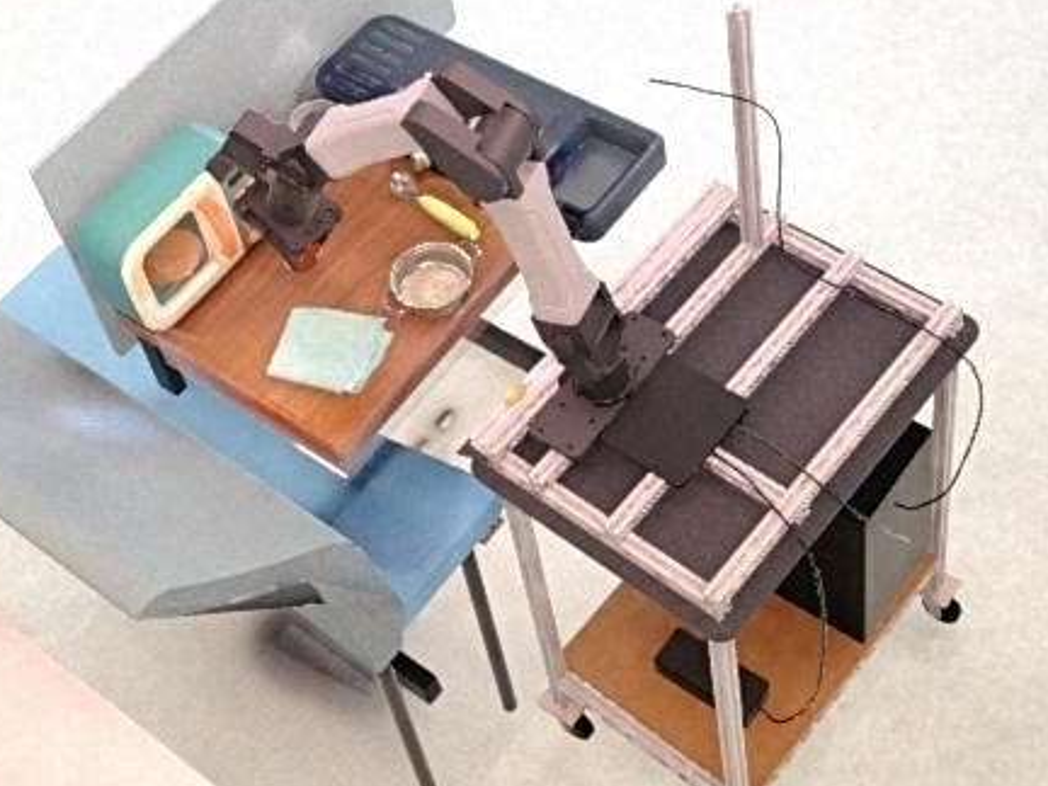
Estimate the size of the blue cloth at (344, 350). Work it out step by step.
Actual size ≈ 12.6 cm
Edges: (281, 336), (380, 359)
Size in pixels = √((380 - 281)² + (359 - 336)²) = 102 px
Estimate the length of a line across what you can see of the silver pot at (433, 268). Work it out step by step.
Actual size ≈ 9.6 cm
Edges: (390, 280), (470, 280)
Size in pixels = 470 - 390 = 80 px
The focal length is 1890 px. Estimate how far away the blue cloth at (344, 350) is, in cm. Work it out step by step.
Distance from the camera = focal length · actual size / size in pixels = 1890 · 12.6 / 102 = 233.5 cm
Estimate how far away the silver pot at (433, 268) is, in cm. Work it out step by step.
Distance from the camera = focal length · actual size / size in pixels = 1890 · 9.6 / 80 = 226.8 cm
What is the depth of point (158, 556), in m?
1.92
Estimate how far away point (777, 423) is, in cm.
209.9
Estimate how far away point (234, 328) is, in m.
2.28
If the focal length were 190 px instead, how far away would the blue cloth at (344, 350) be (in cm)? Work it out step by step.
Distance from the camera = focal length · actual size / size in pixels = 190 · 12.6 / 102 = 23.5 cm
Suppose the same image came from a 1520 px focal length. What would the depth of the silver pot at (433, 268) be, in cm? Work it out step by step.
Distance from the camera = focal length · actual size / size in pixels = 1520 · 9.6 / 80 = 182.4 cm
